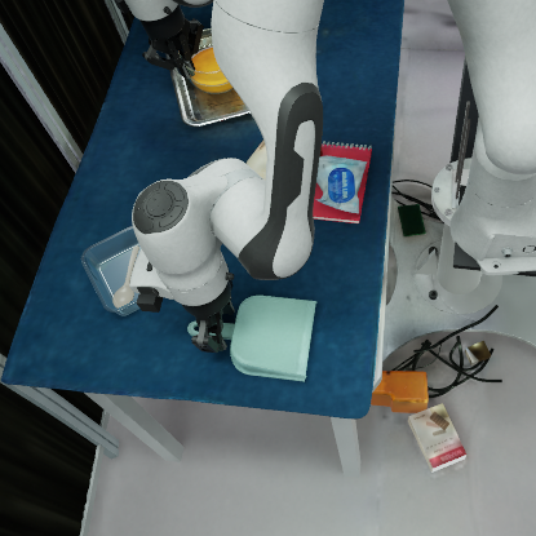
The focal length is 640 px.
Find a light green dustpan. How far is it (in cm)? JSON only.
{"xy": [271, 341], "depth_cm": 102.4}
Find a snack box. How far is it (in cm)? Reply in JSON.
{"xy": [447, 442], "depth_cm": 163.1}
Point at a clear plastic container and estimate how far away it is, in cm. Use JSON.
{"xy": [103, 266], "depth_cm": 112.3}
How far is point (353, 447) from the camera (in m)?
1.39
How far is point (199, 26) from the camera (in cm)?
120.3
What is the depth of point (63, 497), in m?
1.42
